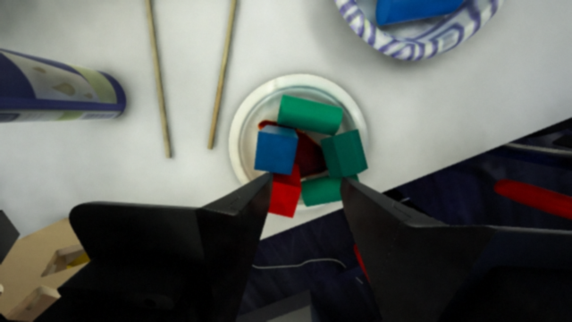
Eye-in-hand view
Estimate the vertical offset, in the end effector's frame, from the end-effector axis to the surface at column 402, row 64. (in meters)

up by 0.080 m

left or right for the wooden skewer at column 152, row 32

left

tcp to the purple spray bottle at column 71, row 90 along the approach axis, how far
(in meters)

about 0.046 m

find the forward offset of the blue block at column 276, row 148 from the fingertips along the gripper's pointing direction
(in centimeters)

about 2.4 cm

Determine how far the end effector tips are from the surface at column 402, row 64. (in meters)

about 0.172 m

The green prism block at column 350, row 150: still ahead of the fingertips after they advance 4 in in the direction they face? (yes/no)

no

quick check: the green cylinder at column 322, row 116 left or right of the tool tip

right

